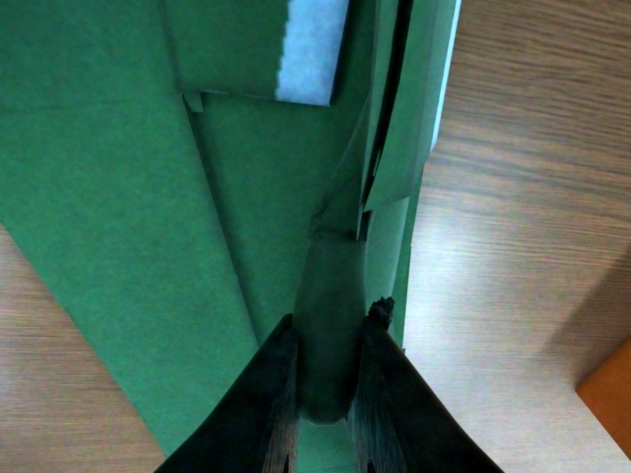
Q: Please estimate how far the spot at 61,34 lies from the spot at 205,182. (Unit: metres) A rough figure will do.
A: From the spot at 61,34 to the spot at 205,182 it is 0.06 m.
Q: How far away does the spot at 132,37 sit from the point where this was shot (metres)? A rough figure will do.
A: Along the camera's viewing axis, the spot at 132,37 is 0.10 m out.
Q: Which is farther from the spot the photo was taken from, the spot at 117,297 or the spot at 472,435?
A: In terms of distance to the camera, between the spot at 117,297 and the spot at 472,435 the larger belongs to the spot at 472,435.
